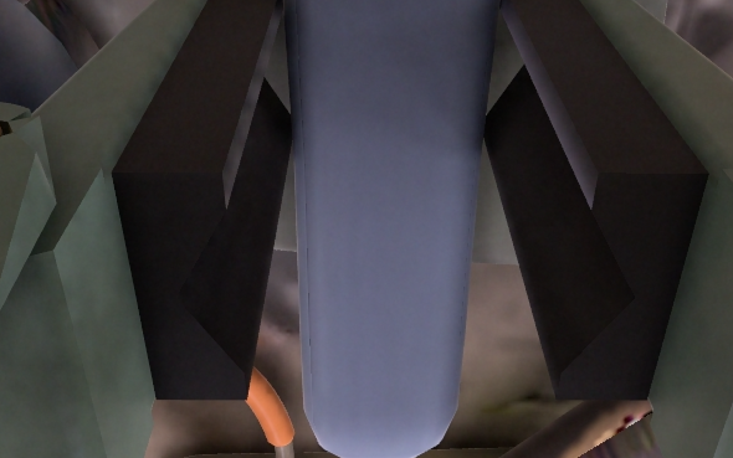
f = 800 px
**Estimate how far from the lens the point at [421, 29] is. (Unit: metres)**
0.089

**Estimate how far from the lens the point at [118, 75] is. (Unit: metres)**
0.066

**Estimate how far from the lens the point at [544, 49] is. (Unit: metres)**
0.074

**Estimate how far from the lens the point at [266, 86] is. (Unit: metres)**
0.101

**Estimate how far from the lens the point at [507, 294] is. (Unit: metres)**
0.171

